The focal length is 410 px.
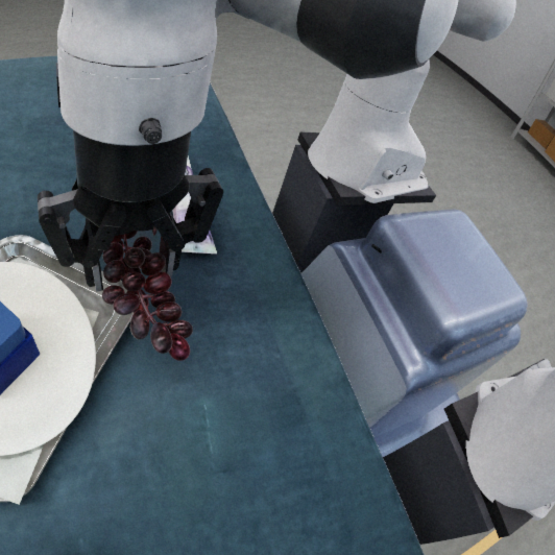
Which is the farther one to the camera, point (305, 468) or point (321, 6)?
point (305, 468)

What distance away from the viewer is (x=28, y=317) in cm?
36.0

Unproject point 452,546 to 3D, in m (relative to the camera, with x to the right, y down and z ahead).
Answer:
(0.566, 0.860, 1.049)

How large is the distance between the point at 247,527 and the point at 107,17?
373mm

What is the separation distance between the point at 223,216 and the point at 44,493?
38.9 cm

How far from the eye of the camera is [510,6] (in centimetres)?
36.9

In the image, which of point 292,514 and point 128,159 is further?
point 292,514

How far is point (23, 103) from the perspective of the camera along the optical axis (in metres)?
0.580

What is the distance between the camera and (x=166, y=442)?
1.116 ft

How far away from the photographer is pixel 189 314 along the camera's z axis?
429 mm

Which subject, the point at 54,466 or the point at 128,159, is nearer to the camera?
the point at 128,159

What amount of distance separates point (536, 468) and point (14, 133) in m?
0.812

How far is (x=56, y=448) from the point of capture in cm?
30.5

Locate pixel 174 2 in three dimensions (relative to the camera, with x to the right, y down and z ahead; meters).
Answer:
(-0.043, -0.119, 0.147)

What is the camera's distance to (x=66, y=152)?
53.1 centimetres

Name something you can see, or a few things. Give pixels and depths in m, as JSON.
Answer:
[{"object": "dark red grapes", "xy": [166, 304], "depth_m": 0.330}, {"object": "white paper napkin", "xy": [15, 475], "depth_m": 0.263}, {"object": "blue toy block", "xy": [0, 334], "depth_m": 0.284}]

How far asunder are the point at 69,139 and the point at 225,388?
44.7 cm

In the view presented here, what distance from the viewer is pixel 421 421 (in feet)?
2.907
